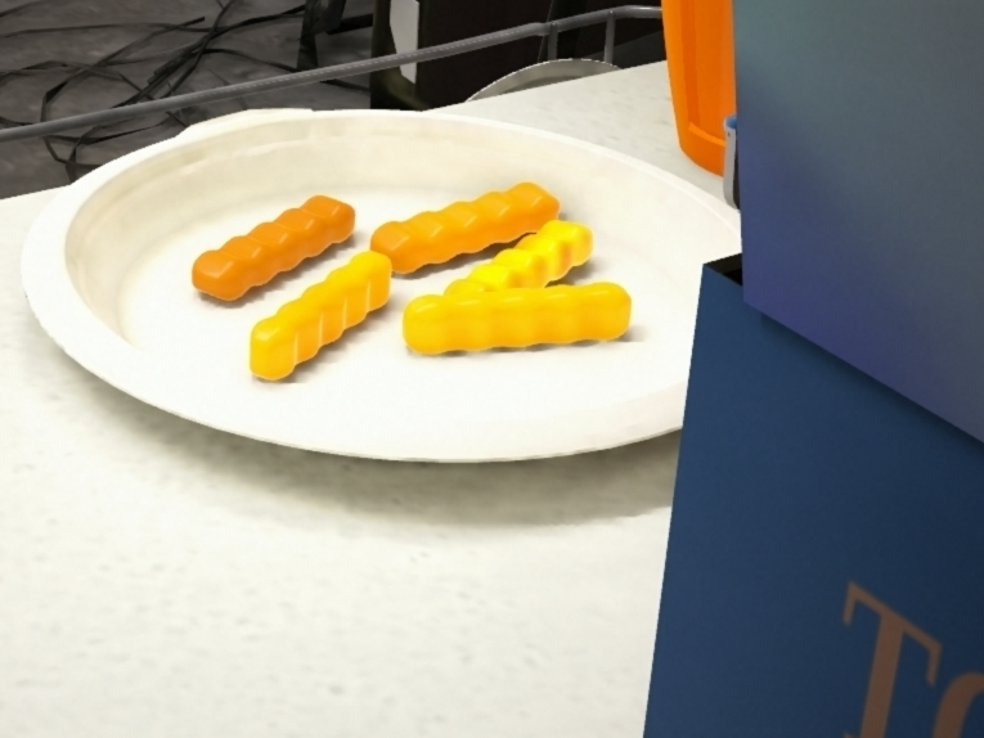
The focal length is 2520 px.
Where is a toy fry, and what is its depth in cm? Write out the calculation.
Pixel: (449, 232)
Endpoints: (457, 201), (472, 251)
Apparent span = √((472 - 457)² + (251 - 201)²) = 52 px
Real span ≈ 1.3 cm
Depth = focal length · real span / apparent span = 2520 · 1.3 / 52 = 63.0 cm
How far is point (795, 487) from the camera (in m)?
0.243
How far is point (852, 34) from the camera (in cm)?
20.8
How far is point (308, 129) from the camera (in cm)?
64.1
